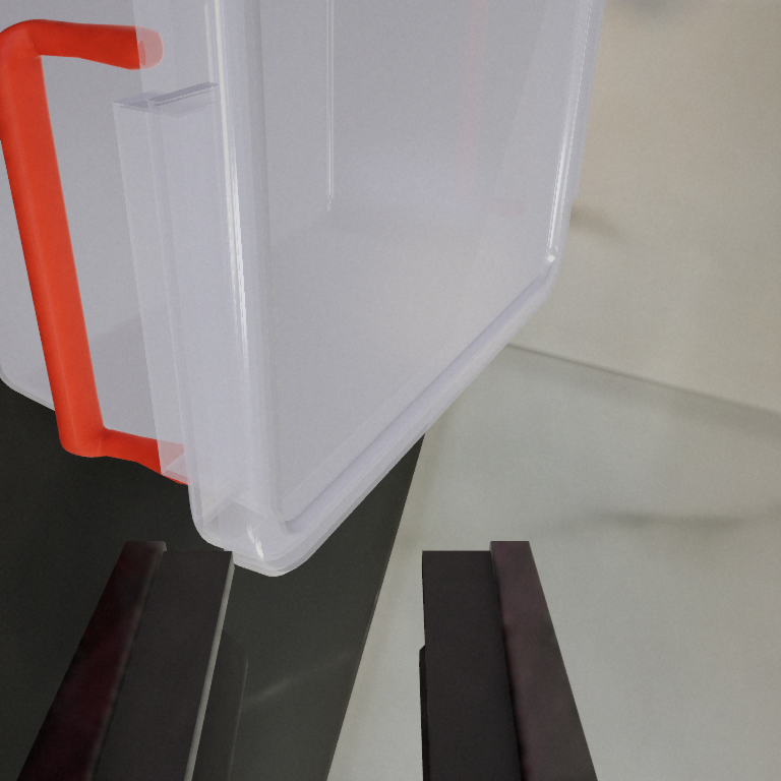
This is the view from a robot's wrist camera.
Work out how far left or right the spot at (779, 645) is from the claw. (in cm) 20.7 right
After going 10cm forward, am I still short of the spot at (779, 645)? yes
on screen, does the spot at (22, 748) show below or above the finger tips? below
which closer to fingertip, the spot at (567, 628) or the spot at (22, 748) spot at (22, 748)
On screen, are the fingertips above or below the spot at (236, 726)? above
